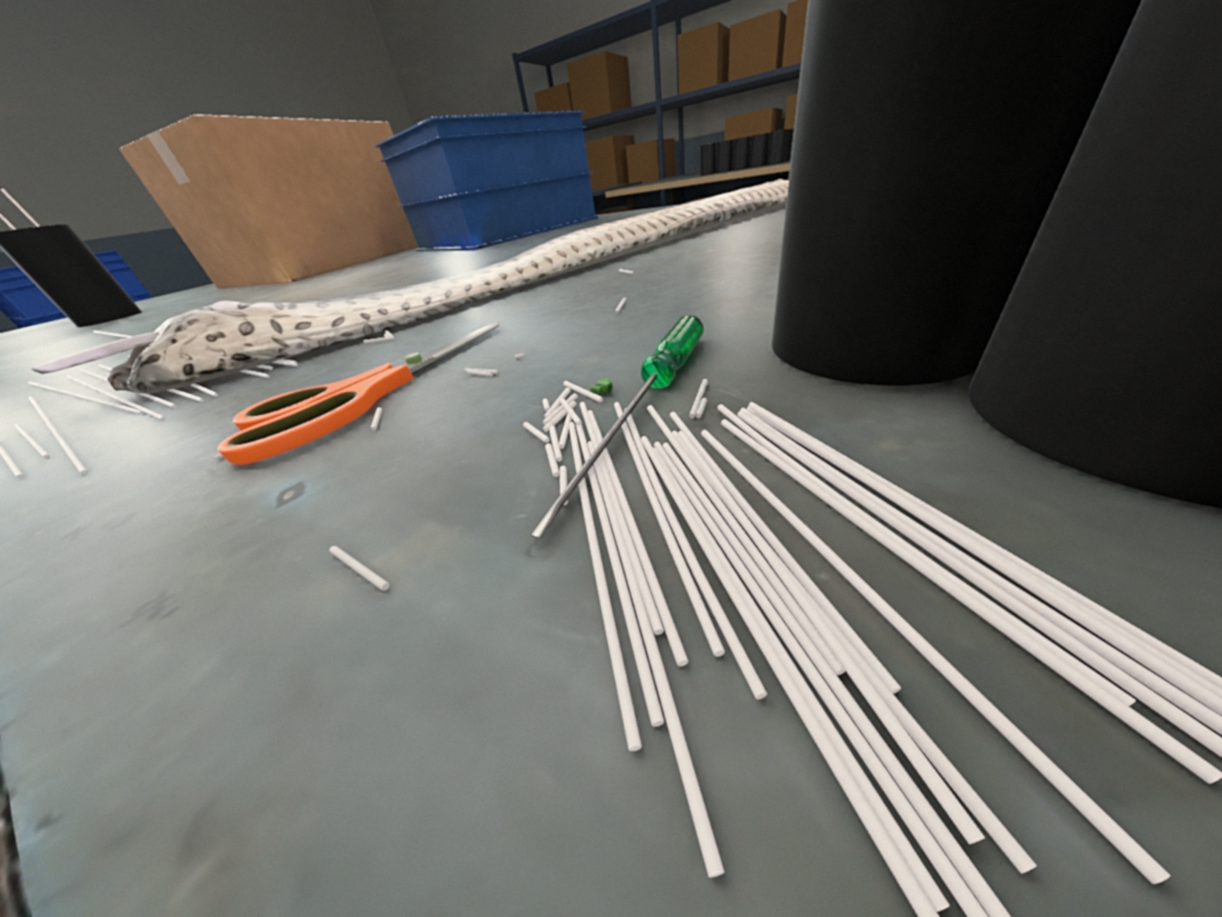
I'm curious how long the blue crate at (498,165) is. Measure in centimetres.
About 47.1 cm.
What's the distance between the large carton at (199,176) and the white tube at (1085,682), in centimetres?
About 129.5 cm.
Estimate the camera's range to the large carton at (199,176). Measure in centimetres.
About 76.5 cm.
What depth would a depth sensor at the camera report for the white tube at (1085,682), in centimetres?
About 7.2 cm.
